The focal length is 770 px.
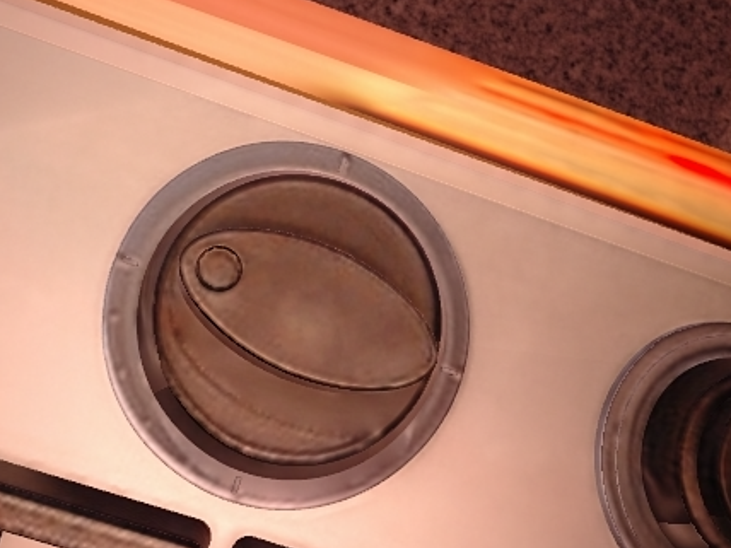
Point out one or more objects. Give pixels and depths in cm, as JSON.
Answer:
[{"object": "knob", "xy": [309, 265], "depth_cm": 10.6}]

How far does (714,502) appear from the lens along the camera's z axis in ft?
0.401

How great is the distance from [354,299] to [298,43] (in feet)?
0.207

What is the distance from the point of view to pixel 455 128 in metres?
0.150

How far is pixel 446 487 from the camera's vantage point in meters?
0.127

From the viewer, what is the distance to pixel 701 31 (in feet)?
2.633

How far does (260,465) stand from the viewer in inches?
4.44

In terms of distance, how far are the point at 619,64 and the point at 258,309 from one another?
75.7 centimetres

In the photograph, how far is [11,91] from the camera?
0.121 meters

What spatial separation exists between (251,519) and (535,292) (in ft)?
0.199

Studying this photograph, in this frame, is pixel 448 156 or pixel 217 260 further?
pixel 448 156

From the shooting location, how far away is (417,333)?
0.107 metres

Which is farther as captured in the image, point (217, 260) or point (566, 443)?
point (566, 443)

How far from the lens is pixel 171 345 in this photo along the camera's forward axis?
110mm

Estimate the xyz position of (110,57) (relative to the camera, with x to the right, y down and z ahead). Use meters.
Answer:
(-0.043, -0.036, 0.125)

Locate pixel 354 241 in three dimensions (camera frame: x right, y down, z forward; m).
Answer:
(-0.002, -0.005, 0.118)

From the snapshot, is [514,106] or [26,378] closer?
[26,378]

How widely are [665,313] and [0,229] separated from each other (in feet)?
0.373
